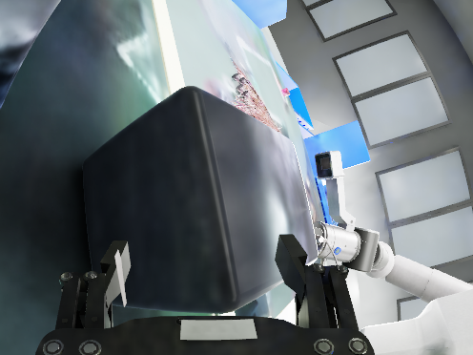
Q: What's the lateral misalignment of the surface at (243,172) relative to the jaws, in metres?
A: Estimate: 0.029 metres right.
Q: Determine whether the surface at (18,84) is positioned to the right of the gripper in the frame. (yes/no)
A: no
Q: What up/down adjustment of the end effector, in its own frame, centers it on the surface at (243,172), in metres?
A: Move 0.020 metres up.
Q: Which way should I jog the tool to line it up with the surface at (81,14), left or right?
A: Confirmed: left.
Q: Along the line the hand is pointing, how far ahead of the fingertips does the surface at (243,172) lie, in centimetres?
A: Roughly 6.8 centimetres.
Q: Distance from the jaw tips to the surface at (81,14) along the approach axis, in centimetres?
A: About 26.7 centimetres, forward only.
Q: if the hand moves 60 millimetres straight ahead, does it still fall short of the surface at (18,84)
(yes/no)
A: yes
